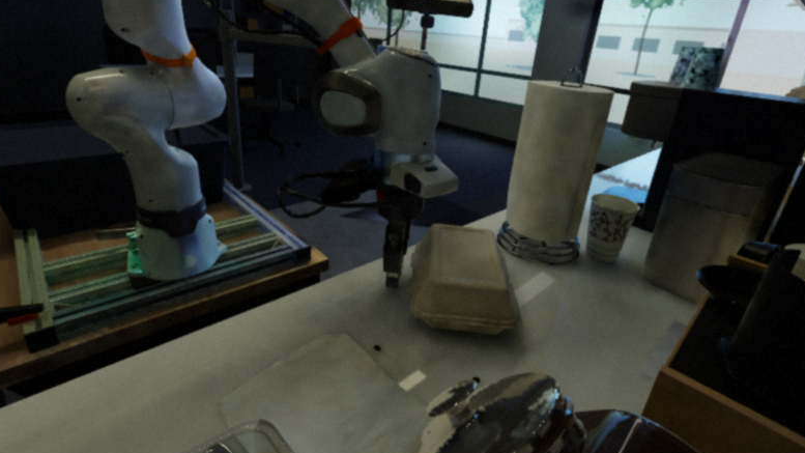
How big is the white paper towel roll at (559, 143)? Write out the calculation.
Real size ≈ 28.7 cm
Edges: (542, 241), (571, 83)
Size in pixels = √((571 − 542)² + (241 − 83)²) = 161 px
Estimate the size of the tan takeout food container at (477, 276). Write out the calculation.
Real size ≈ 15.6 cm
Edges: (412, 272), (511, 284)
Size in pixels = √((511 − 412)² + (284 − 272)²) = 100 px
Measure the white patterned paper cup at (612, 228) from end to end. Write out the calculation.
Real size ≈ 13.5 cm
Edges: (609, 262), (616, 196)
Size in pixels = √((616 − 609)² + (262 − 196)²) = 66 px
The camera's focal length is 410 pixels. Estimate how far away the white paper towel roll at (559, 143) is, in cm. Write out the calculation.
Distance from the camera = focal length × real size ÷ size in pixels = 410 × 28.7 ÷ 161 = 73.1 cm
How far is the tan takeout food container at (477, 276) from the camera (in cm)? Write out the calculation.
Distance from the camera = focal length × real size ÷ size in pixels = 410 × 15.6 ÷ 100 = 64.0 cm
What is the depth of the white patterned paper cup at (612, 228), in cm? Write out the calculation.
Distance from the camera = focal length × real size ÷ size in pixels = 410 × 13.5 ÷ 66 = 83.9 cm
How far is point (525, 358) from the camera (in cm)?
55.2
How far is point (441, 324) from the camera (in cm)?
58.1
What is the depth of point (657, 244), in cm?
73.6
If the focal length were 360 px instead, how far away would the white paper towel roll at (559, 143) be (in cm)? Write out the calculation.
Distance from the camera = focal length × real size ÷ size in pixels = 360 × 28.7 ÷ 161 = 64.2 cm
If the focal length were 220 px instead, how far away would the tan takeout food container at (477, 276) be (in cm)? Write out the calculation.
Distance from the camera = focal length × real size ÷ size in pixels = 220 × 15.6 ÷ 100 = 34.3 cm
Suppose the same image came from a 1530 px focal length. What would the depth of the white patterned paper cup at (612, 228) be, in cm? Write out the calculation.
Distance from the camera = focal length × real size ÷ size in pixels = 1530 × 13.5 ÷ 66 = 313.0 cm
